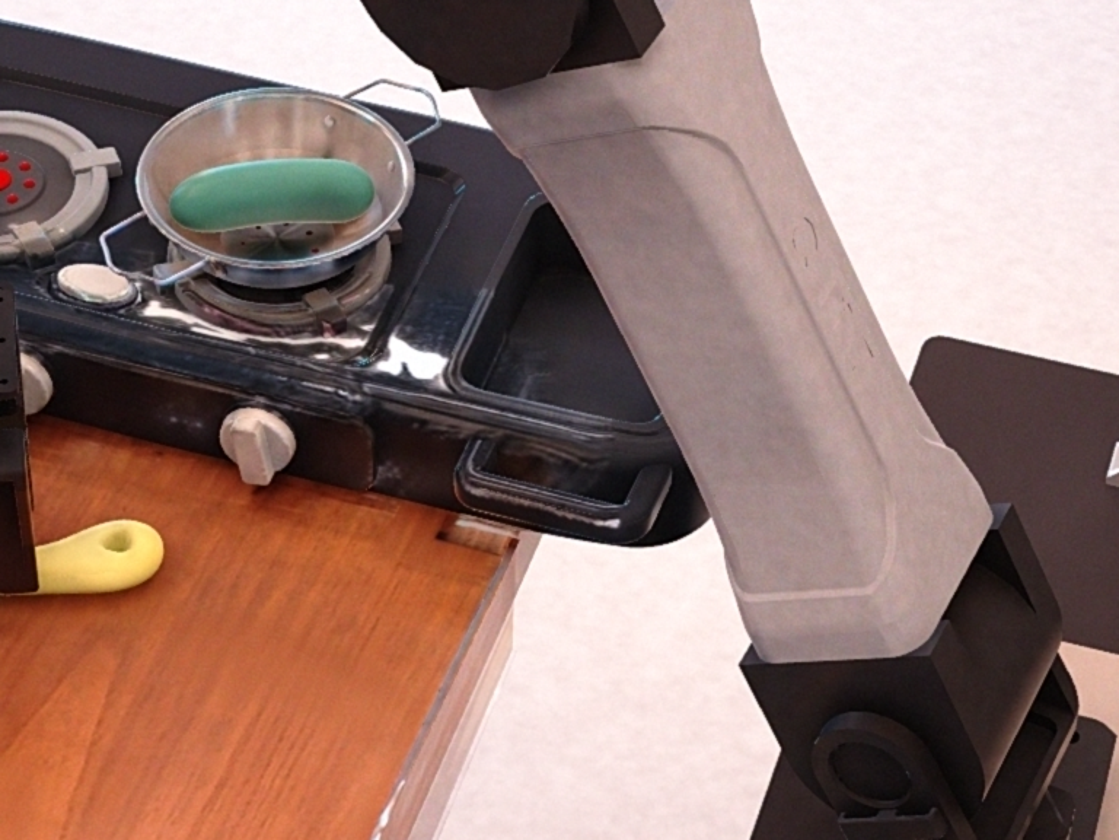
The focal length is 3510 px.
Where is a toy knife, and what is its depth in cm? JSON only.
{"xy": [124, 559], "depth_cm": 118.7}
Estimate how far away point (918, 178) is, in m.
2.50
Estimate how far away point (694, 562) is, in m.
2.22
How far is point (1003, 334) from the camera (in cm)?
238.2
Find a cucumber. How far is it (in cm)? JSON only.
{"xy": [217, 196], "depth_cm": 123.3}
